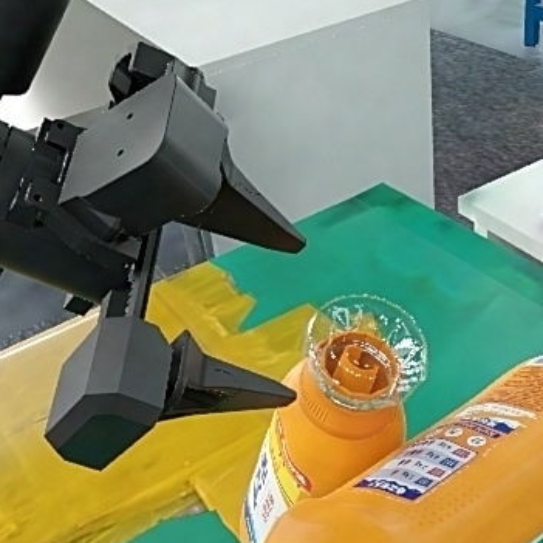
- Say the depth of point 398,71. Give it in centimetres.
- ~188.6 centimetres
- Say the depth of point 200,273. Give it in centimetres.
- ~101.0 centimetres
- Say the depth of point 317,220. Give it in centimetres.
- ~107.7 centimetres
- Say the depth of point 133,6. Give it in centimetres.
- ~205.4 centimetres
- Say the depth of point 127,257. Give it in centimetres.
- ~33.6 centimetres
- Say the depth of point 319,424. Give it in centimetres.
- ~44.6 centimetres
